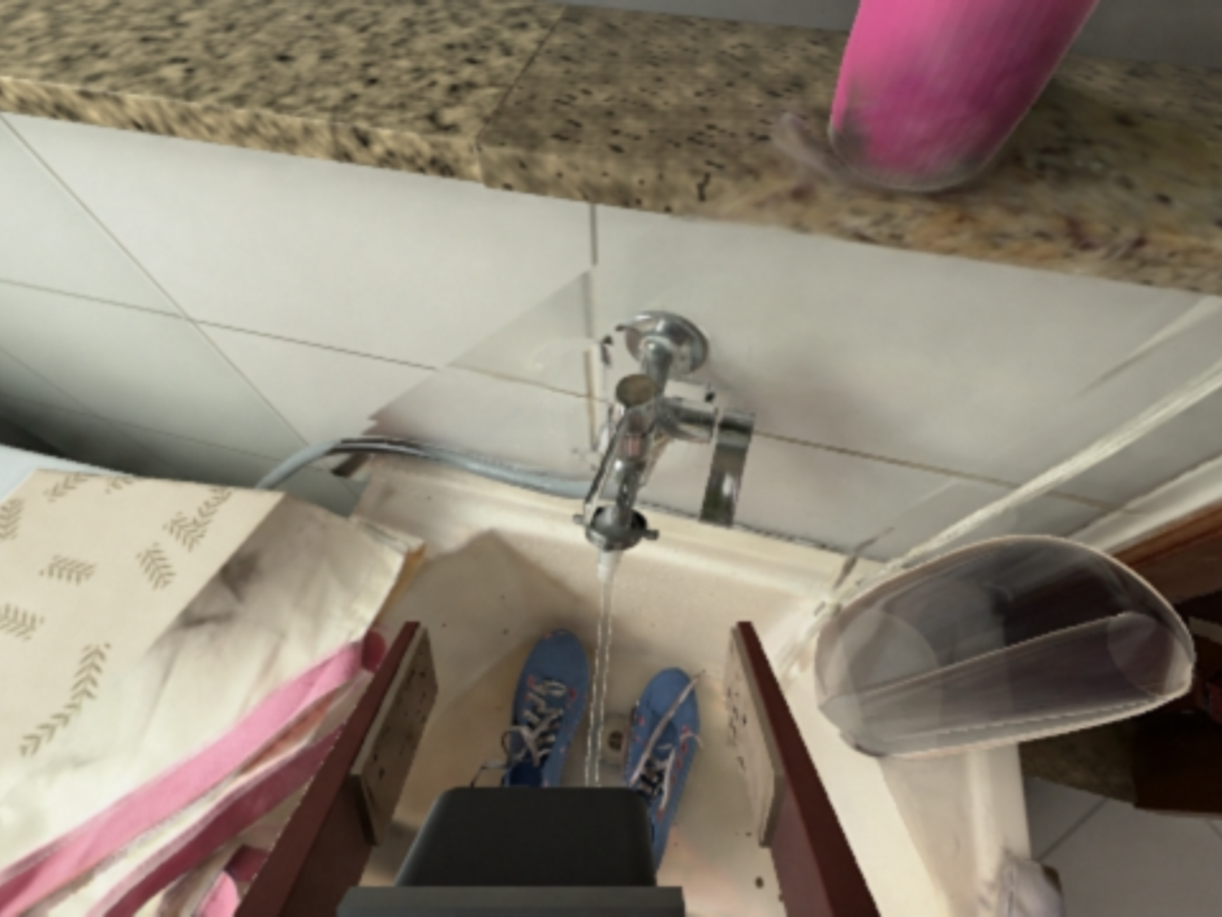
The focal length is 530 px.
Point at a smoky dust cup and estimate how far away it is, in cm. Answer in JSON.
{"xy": [1017, 661], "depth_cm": 22.3}
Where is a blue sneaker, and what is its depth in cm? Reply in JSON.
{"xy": [558, 711], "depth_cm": 59.0}
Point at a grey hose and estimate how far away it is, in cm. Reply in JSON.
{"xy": [314, 454], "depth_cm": 52.2}
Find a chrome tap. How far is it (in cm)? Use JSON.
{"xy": [660, 360], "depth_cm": 29.5}
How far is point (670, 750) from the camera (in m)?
0.58
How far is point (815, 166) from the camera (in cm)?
20.8
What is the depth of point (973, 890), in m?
0.36
